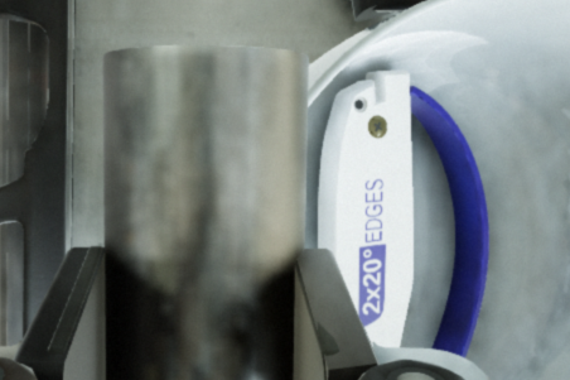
1. Would you say the knife sharpener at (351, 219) is less than 2 inches from the gripper's fingertips? (Y/N)
N
